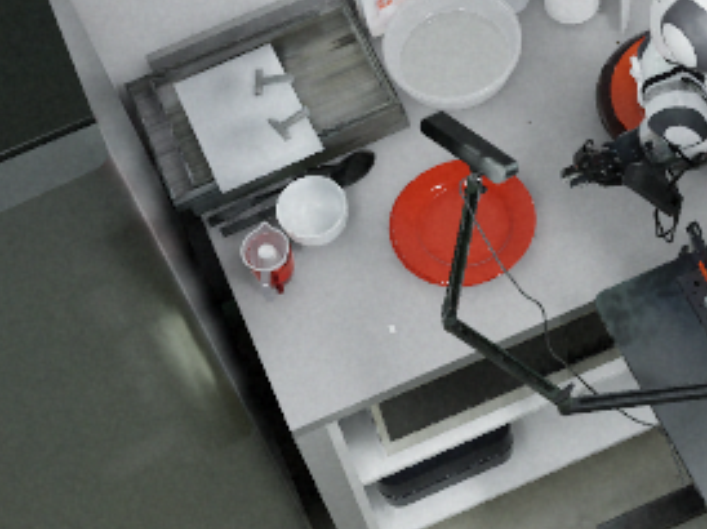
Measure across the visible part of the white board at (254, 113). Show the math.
Actual size ≈ 20.2 cm
Endpoints: (198, 139), (296, 95)
Size in pixels = √((296 − 198)² + (139 − 95)²) = 107 px
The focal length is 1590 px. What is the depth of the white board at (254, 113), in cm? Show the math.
Distance = focal length × actual size ÷ size in pixels = 1590 × 20.2 ÷ 107 = 300.2 cm
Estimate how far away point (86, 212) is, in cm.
211.1
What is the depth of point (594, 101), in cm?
299.4
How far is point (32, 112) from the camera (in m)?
2.106
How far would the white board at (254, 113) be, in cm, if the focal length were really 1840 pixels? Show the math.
Distance = focal length × actual size ÷ size in pixels = 1840 × 20.2 ÷ 107 = 347.4 cm
